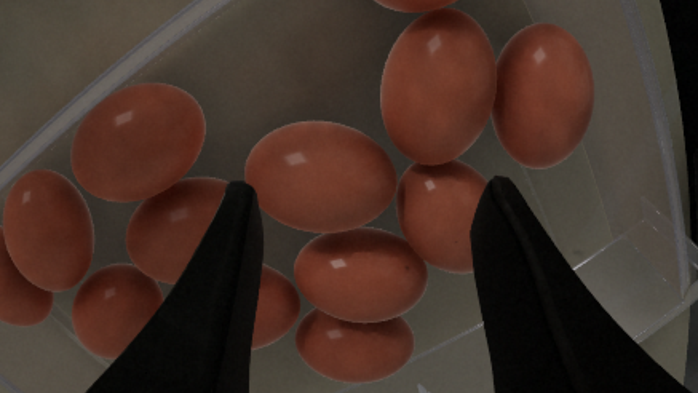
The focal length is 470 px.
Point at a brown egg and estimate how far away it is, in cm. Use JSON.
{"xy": [430, 74], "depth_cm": 14.8}
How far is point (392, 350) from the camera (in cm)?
19.7
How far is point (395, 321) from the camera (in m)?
0.206
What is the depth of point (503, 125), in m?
0.168
